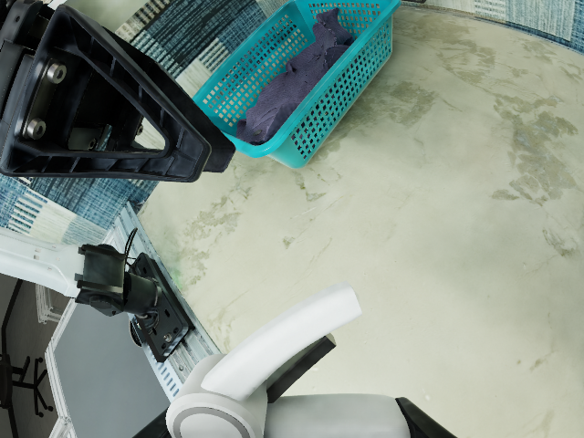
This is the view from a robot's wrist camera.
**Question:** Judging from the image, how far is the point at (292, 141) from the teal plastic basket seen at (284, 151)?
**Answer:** 1.6 centimeters.

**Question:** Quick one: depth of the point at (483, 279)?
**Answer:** 26.7 centimeters.

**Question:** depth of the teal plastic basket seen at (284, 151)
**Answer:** 37.3 centimeters.

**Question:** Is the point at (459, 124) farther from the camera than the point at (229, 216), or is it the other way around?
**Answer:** The point at (229, 216).

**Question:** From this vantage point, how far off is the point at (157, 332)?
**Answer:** 41.5 centimeters.

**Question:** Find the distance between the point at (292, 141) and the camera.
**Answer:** 37.3 centimeters.

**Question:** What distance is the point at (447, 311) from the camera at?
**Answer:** 27.3 centimeters.

